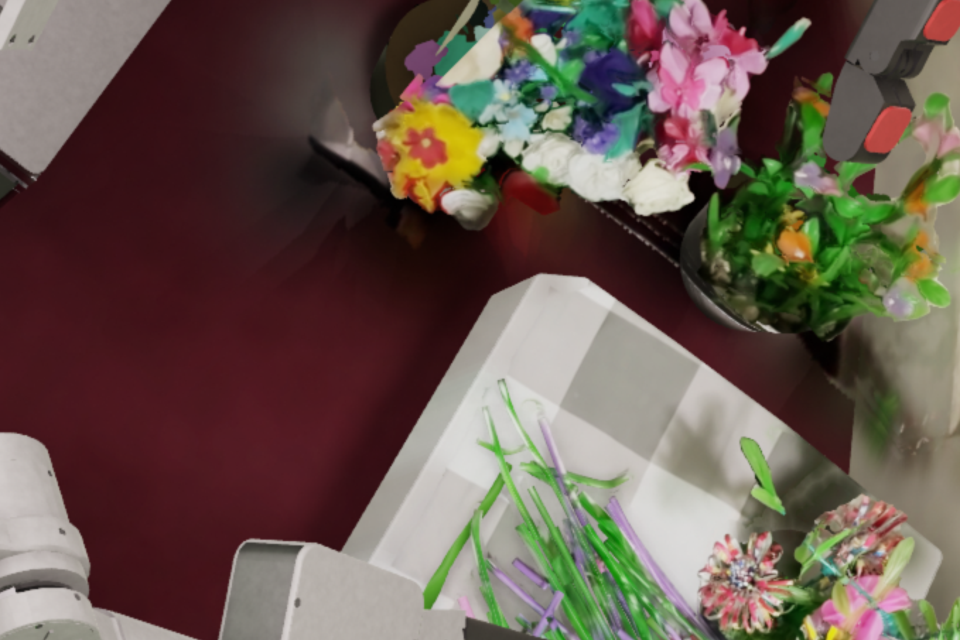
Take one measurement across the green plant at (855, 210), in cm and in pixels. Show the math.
Physical size ≈ 17.6 cm
Edges: (714, 192), (934, 221)
Apparent size = √((934 - 714)² + (221 - 192)²) = 222 px
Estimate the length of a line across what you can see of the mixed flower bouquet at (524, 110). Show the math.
Physical size ≈ 29.2 cm
Edges: (373, 110), (740, 110)
Apparent size = 740 - 373 = 367 px
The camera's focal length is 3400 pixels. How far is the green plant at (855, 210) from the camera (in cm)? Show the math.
Depth = focal length × physical size / apparent size = 3400 × 17.6 / 222 = 269.5 cm
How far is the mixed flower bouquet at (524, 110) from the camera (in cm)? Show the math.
Depth = focal length × physical size / apparent size = 3400 × 29.2 / 367 = 270.5 cm
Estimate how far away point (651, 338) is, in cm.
246.8
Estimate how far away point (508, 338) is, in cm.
242.3
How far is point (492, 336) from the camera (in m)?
2.440
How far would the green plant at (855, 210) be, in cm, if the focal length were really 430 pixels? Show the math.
Depth = focal length × physical size / apparent size = 430 × 17.6 / 222 = 34.1 cm
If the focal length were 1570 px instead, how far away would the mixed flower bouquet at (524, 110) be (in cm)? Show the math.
Depth = focal length × physical size / apparent size = 1570 × 29.2 / 367 = 124.9 cm
